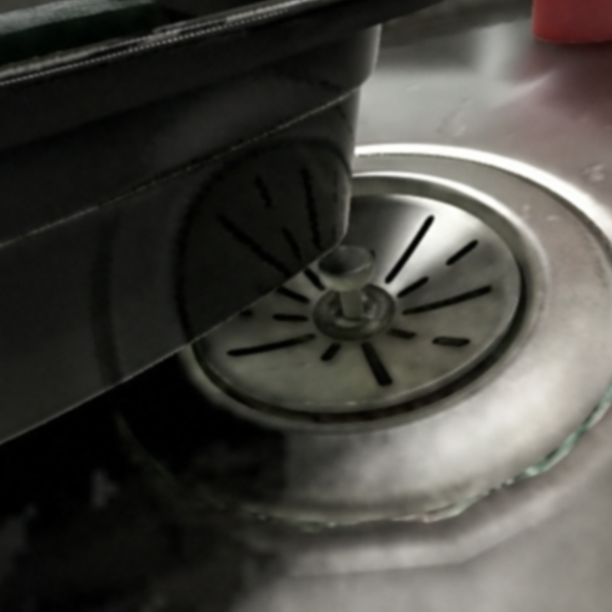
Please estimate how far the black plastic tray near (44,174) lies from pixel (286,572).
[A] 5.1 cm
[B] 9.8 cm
A

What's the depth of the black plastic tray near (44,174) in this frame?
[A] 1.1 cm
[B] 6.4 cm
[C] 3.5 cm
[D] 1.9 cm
C

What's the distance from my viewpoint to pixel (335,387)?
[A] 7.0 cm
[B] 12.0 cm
A

